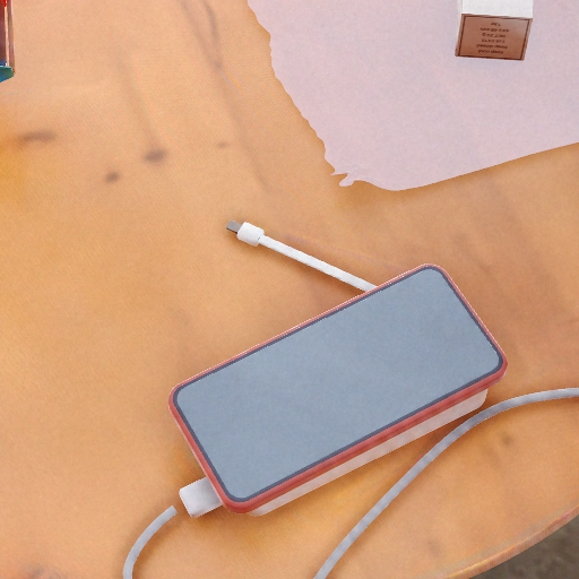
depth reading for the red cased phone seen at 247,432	29.6 inches
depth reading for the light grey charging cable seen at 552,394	31.7 inches
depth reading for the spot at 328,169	34.9 inches
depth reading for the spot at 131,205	34.3 inches
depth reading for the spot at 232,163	34.9 inches
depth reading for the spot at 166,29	37.0 inches
